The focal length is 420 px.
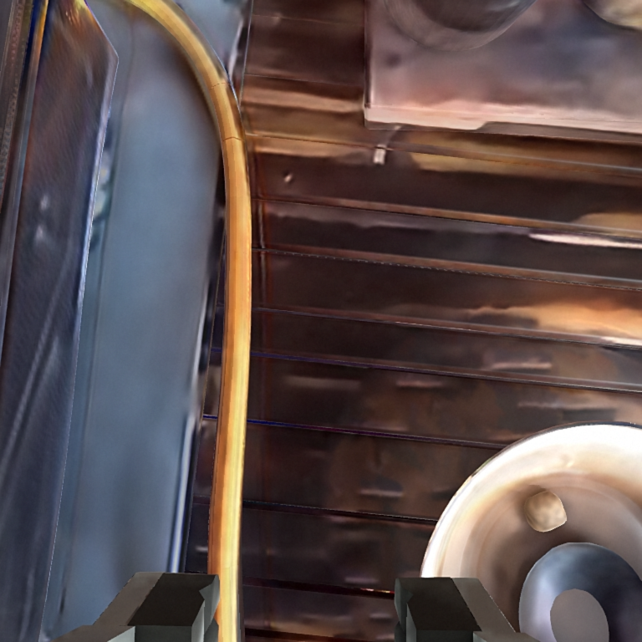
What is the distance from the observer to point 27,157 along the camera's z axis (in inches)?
7.04

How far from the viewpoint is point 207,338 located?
262mm

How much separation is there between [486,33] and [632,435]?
0.754 feet

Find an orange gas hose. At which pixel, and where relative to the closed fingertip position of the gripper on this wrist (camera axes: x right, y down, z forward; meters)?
(226,617), offset (-0.045, 0.095, 0.132)

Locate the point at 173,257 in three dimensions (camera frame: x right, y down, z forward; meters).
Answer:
(-0.094, -0.041, 0.266)

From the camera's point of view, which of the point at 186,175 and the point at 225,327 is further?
the point at 186,175

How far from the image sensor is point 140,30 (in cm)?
28.0

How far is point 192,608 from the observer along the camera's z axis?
0.07 m

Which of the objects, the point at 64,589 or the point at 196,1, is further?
the point at 196,1

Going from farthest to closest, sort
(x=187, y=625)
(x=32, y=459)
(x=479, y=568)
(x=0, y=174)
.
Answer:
(x=479, y=568) > (x=32, y=459) > (x=0, y=174) > (x=187, y=625)

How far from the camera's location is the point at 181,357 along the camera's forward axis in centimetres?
26.1

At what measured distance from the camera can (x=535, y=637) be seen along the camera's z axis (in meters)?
0.23

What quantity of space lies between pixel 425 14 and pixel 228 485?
0.27 m

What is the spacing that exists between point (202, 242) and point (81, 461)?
6.07 inches

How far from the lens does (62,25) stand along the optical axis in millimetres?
196

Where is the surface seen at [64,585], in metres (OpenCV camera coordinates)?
(-0.153, 0.158, 0.250)

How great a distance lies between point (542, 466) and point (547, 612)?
83 mm

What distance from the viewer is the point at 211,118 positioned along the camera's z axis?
0.903ft
